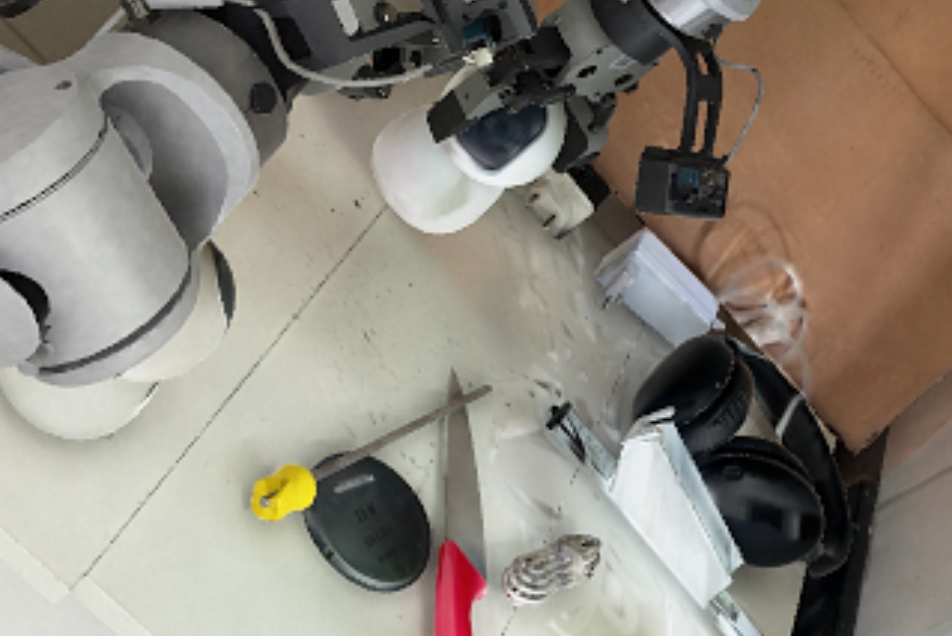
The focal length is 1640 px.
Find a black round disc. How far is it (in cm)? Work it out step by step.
Pixel: (353, 538)
Edges: (339, 471), (403, 588)
Apparent size = sqrt((403 - 339)^2 + (588 - 471)^2) = 133 px
Physical size ≈ 7.4 cm
Depth = focal length * physical size / apparent size = 1640 * 7.4 / 133 = 91.2 cm
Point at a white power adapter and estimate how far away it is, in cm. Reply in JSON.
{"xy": [631, 279], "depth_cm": 120.0}
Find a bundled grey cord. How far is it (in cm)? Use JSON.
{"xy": [559, 559], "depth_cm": 100.0}
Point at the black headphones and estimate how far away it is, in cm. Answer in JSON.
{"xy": [792, 476], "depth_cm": 113.7}
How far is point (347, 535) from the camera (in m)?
0.895
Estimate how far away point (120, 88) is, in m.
0.624
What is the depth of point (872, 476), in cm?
135.4
